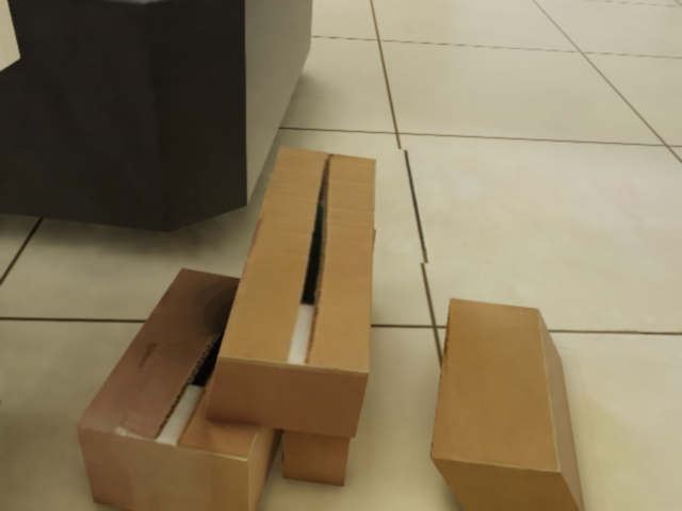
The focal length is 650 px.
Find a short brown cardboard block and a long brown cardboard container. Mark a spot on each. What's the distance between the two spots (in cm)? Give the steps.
Short brown cardboard block: pixel (491, 459), depth ≈ 42.0 cm
Long brown cardboard container: pixel (315, 364), depth ≈ 35.7 cm
Difference across the image ≈ 13.2 cm
Depth difference = 42.0 - 35.7 = 6.3 cm
Total distance = sqrt(difference across the image^2 + depth difference^2) = sqrt(13.2^2 + 6.3^2) = 14.6 cm
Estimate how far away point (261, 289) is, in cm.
40.1
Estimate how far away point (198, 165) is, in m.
0.593
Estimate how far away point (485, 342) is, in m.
0.509
